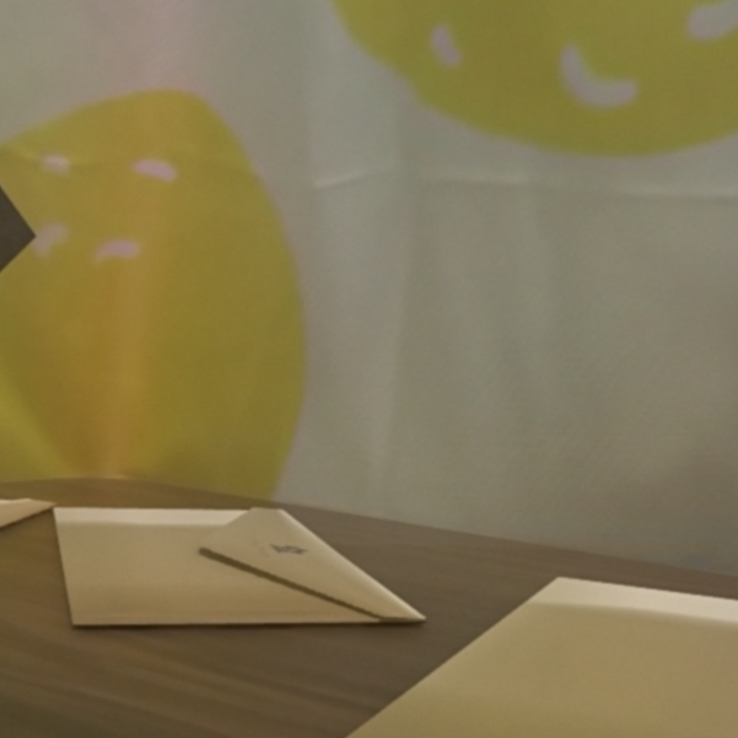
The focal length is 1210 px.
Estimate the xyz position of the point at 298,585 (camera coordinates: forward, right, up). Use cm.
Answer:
(40.8, -2.4, -7.4)

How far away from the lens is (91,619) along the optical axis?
345mm

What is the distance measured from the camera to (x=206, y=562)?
0.44 metres

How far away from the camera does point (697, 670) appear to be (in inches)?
12.92

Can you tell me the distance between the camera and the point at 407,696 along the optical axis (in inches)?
11.33

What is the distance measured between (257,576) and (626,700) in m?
0.16

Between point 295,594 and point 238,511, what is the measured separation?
17.3cm

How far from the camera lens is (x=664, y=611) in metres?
0.40

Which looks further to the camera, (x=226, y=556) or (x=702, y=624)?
(x=226, y=556)

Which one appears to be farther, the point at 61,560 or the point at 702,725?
the point at 61,560

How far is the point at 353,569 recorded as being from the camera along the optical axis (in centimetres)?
43.8

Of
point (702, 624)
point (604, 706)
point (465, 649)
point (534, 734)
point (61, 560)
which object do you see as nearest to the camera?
point (534, 734)

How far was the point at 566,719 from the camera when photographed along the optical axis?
0.28 m

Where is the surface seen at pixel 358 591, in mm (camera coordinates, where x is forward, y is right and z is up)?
(399, -4, -74)

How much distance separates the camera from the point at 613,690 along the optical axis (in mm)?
304

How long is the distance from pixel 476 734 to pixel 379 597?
0.13 meters

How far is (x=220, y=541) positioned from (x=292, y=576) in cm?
6.3
